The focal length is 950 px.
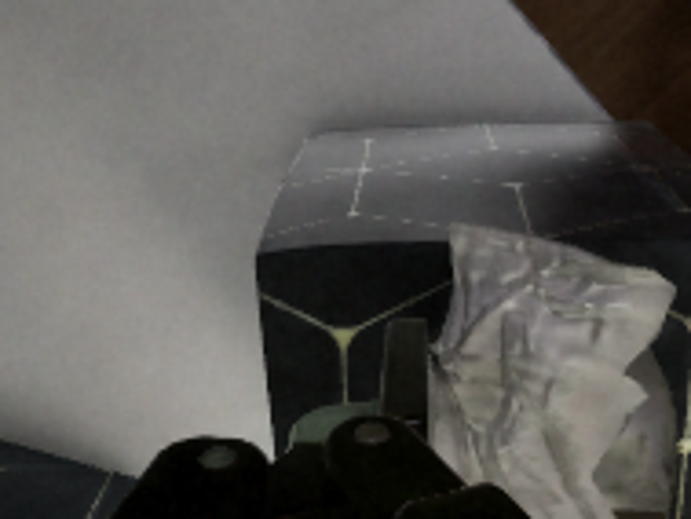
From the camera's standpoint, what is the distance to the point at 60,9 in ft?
1.018

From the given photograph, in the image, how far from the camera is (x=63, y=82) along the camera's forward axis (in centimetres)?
31.7

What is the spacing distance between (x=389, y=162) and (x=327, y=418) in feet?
0.450

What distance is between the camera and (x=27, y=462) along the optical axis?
1.155 feet

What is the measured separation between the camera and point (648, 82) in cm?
103.3

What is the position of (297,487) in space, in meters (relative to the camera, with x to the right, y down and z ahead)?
(-0.006, 0.028, 0.116)

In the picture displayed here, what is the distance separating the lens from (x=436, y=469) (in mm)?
108

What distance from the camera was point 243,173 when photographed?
32.3 centimetres

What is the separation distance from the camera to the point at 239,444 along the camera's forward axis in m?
0.116

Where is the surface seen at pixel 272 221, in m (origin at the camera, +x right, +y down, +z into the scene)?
(-0.015, -0.008, 0.214)

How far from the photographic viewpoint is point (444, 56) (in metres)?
0.307

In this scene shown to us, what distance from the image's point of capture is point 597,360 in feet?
0.544

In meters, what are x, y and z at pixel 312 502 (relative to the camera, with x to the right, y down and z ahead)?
(-0.004, 0.030, 0.113)

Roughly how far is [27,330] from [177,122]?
9.4cm
